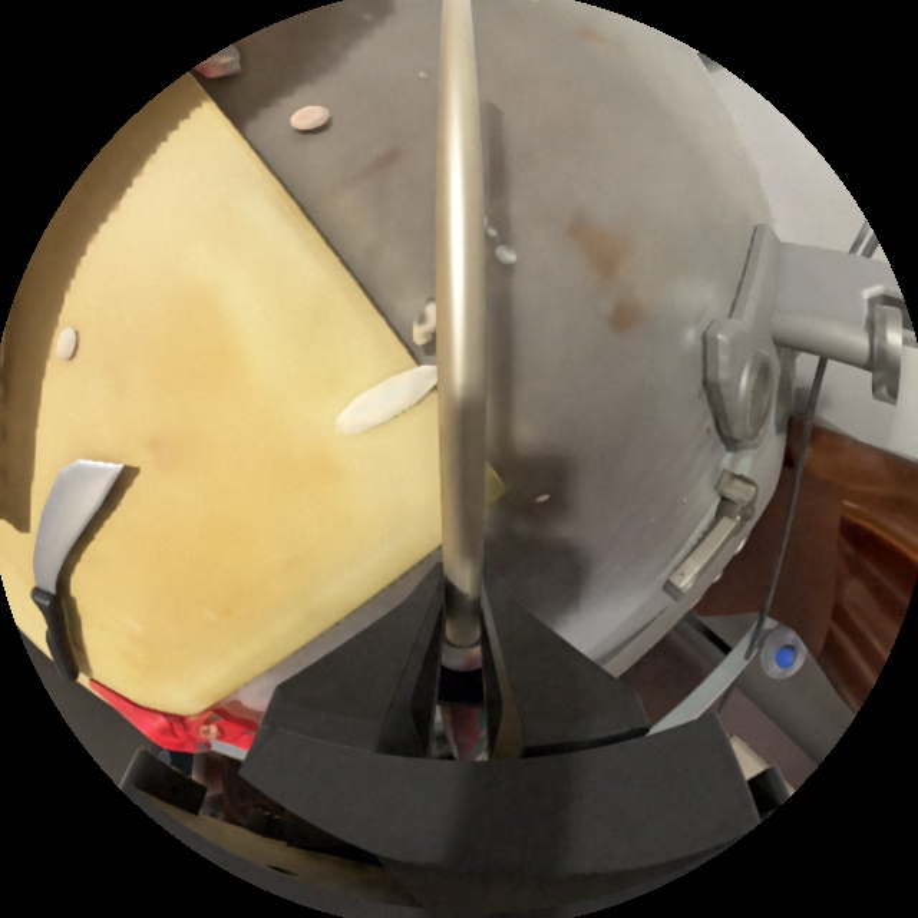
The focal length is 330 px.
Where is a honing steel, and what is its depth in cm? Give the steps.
Location: (458, 445)
Opposite edges: (437, 380), (486, 380)
Span in the image = 486 - 437 = 49 px
Actual span ≈ 1.2 cm
Distance from the camera = focal length × actual span / span in the image = 330 × 1.2 / 49 = 8.1 cm
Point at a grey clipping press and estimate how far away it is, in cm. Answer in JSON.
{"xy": [735, 373], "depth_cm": 21.1}
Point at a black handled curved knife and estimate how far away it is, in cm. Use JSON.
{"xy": [101, 479], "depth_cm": 8.4}
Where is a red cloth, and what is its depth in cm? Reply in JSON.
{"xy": [233, 727], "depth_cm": 16.5}
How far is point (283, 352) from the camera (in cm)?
11.2
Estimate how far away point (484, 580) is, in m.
0.09
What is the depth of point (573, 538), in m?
0.24
